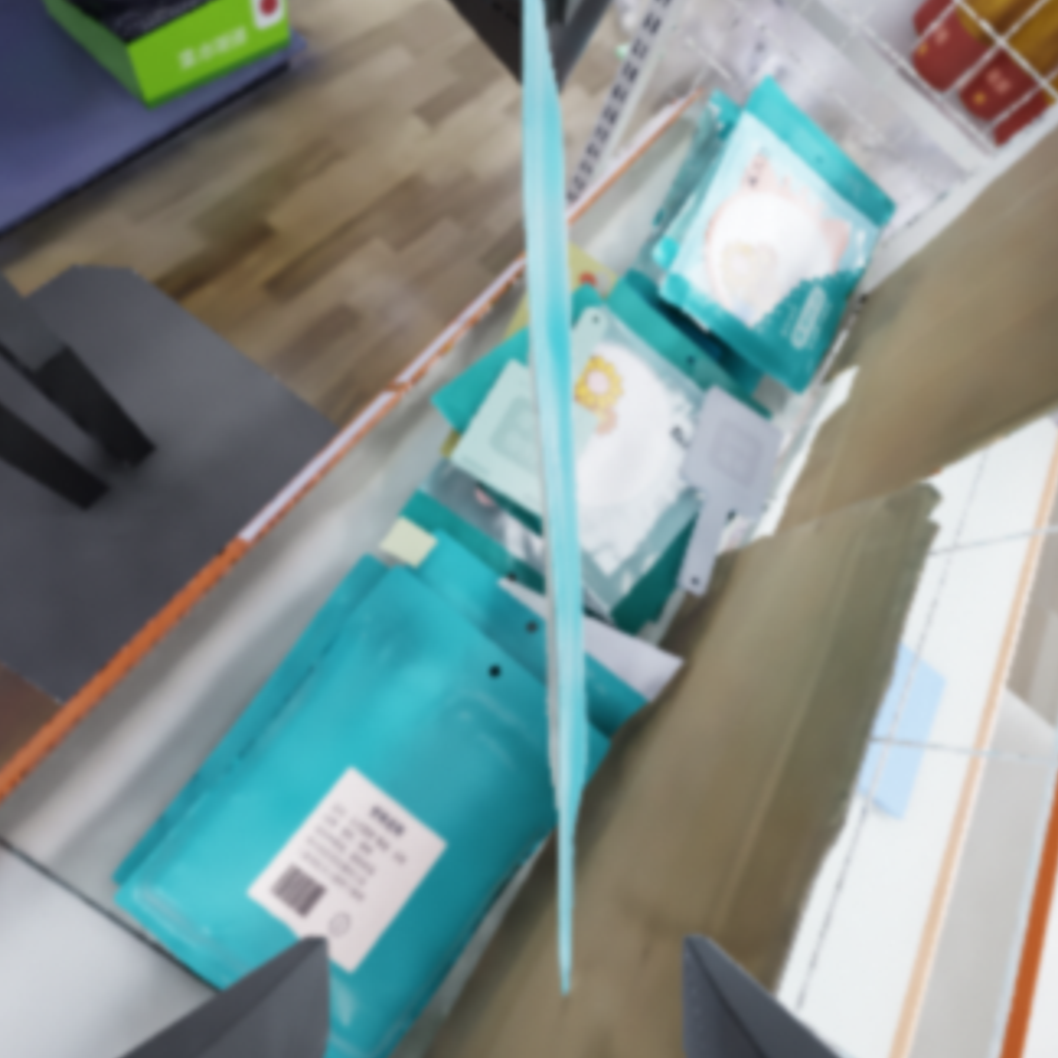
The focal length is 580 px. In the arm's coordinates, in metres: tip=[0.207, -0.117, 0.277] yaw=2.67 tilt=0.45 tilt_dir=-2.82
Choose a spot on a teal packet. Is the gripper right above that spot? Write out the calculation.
Teal packet: at (556, 569)
Where the gripper would land: (381, 739)
Error right in the picture ≈ 0.007 m
Error up in the picture ≈ 0.054 m
Picture right, in the arm's axes = (cos(yaw), sin(yaw)) = (cos(2.67), sin(2.67)) = (-0.891, 0.454)
Picture up, in the arm's axes = (-sin(yaw), cos(yaw)) = (-0.454, -0.891)
Move = error right × picture right + error up × picture up = 0.007 × (-0.891, 0.454) + 0.054 × (-0.454, -0.891) = (-0.031, -0.045) m
Target = tip + move = (0.207, -0.117) + (-0.031, -0.045) = (0.176, -0.162) m
Distance to move = √((-0.031)² + (-0.045)²) = 0.055 m
Lined up (within 0.02 m)? 0.055 ≥ 0.02, so no
